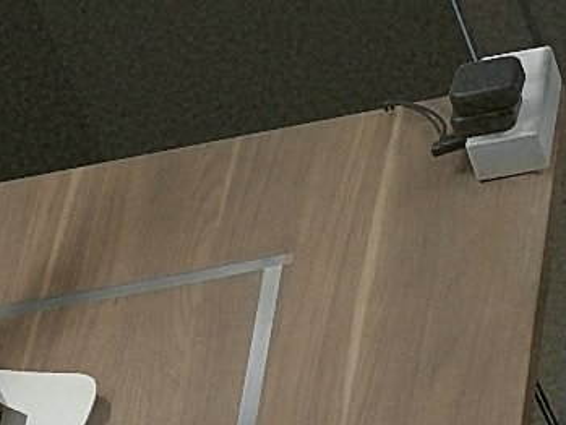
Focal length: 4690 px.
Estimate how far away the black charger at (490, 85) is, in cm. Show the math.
True size ≈ 7.3 cm
Edge pixels: (449, 93), (525, 79)
Size in the image = √((525 - 449)² + (93 - 79)²) = 77 px
Depth = focal length × true size / size in the image = 4690 × 7.3 / 77 = 444.6 cm
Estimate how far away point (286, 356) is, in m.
4.353
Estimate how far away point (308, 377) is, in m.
4.316
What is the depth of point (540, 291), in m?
4.301
